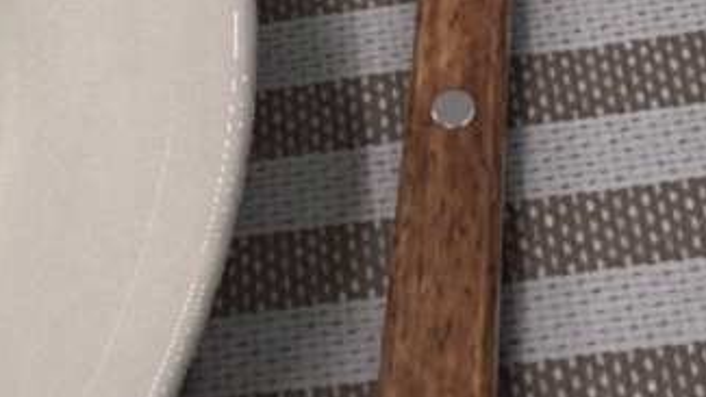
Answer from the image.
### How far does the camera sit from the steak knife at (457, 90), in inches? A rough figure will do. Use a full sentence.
Along the camera's viewing axis, the steak knife at (457, 90) is 6 inches out.

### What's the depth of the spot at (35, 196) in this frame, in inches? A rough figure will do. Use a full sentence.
As far as I can tell, the spot at (35, 196) is 6 inches from the camera.

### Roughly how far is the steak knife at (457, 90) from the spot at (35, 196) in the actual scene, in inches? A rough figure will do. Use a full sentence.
The actual distance between the steak knife at (457, 90) and the spot at (35, 196) is close to 2 inches.

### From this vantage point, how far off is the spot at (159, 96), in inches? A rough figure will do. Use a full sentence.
The distance from the camera to the spot at (159, 96) is 6 inches.

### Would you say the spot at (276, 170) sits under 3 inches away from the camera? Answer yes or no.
No.

